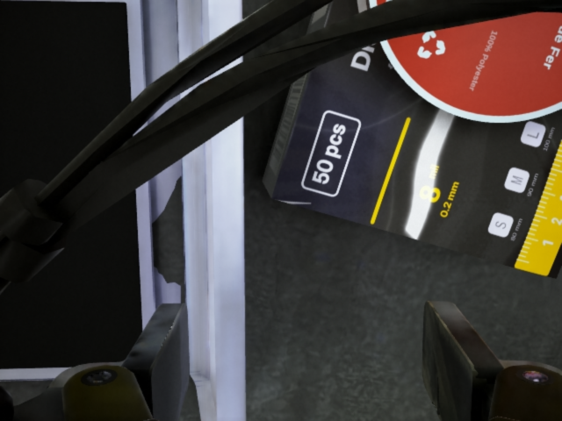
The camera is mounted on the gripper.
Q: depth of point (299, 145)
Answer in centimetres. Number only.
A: 23.0
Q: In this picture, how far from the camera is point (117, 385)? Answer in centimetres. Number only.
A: 9.3
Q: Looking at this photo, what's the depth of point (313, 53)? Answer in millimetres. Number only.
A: 53
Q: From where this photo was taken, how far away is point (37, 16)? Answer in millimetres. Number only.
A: 258
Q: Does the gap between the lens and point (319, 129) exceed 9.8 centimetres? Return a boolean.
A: true
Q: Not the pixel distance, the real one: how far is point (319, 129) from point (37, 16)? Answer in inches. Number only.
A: 5.5
